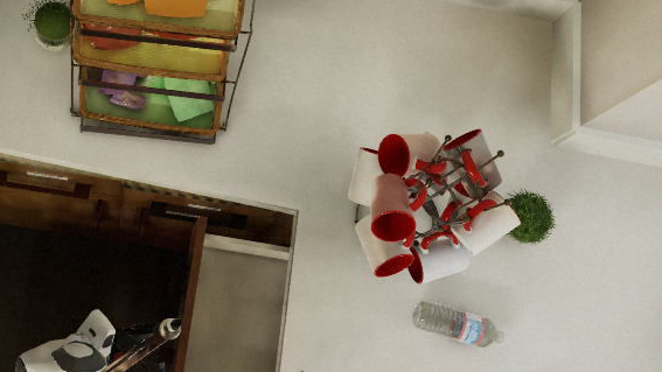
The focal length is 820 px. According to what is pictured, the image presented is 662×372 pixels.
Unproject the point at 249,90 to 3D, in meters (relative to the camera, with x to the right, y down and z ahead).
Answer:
(-0.185, -0.216, 1.844)

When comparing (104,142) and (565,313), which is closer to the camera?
(104,142)

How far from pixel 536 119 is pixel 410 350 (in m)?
0.643

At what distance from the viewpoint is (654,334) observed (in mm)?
1947

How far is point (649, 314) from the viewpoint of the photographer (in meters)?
1.957

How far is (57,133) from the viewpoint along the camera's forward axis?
1.709 metres

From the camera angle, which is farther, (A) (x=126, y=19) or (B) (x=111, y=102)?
(B) (x=111, y=102)

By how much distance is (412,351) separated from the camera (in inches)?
70.52

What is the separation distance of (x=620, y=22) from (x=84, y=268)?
1.646m

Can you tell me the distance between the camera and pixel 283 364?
171.3cm

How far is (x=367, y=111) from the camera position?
6.249 ft

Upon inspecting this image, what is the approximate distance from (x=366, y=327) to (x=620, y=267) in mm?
631

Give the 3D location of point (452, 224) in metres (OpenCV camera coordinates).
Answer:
(0.221, 0.070, 1.540)

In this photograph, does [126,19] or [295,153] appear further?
[295,153]

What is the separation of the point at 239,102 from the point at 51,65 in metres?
0.418

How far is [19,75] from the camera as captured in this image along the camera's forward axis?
5.635ft

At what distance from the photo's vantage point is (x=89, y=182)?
179.8cm
